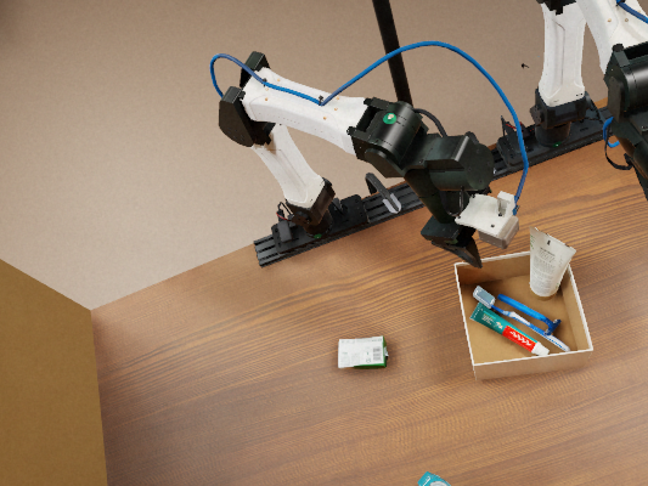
Of the blue razor at [550, 322] and the point at [212, 94], the more distant from the viewpoint is the point at [212, 94].
The depth of the white tube at [550, 255] is 93.1 centimeters.
Seen from the camera, the point at [506, 374] lies at a depth of 101.8 centimeters.
The camera is separated from the open box at [491, 360] by 104.8 centimeters.
The point at [254, 320] sits 120.3 centimeters from the camera.
